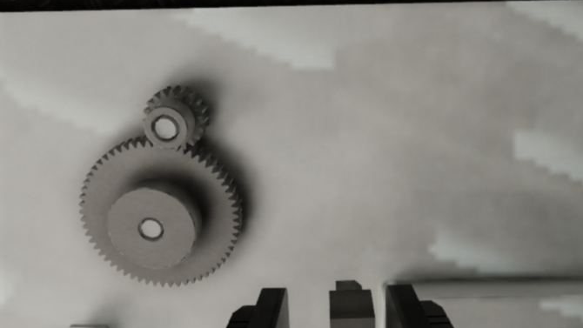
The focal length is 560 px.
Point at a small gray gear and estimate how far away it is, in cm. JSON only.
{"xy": [180, 108], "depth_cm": 19.6}
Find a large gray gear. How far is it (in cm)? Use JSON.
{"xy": [193, 191], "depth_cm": 21.6}
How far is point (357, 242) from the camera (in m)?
0.236
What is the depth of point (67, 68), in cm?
20.7
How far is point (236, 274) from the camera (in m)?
0.242
